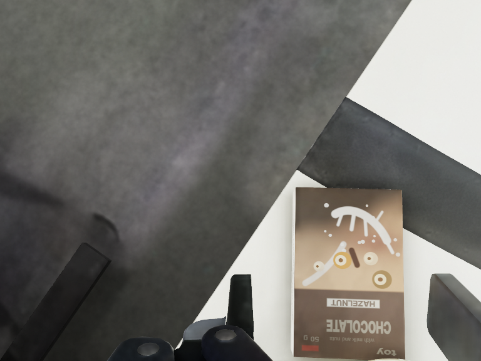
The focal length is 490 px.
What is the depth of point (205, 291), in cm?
100.4
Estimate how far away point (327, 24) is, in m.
1.081
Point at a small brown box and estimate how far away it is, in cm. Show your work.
Position in the image: (344, 244)
Endpoints: (347, 359), (350, 188)
Apparent span = sqrt((350 - 347)^2 + (359 - 188)^2) = 171 px
Real span ≈ 7.5 cm
Depth = focal length * real span / apparent span = 490 * 7.5 / 171 = 21.5 cm
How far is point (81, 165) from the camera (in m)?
1.054
